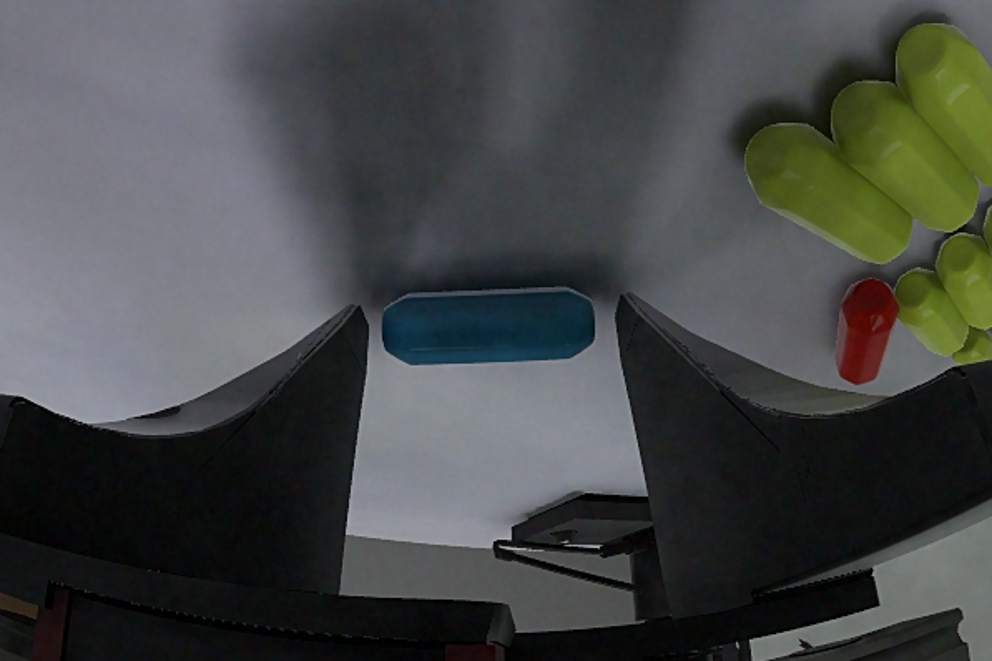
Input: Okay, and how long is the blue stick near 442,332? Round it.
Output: 5 centimeters
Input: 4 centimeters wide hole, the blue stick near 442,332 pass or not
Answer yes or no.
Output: yes
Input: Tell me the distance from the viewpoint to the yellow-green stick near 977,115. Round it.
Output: 8 centimeters
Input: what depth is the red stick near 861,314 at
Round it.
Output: 14 centimeters
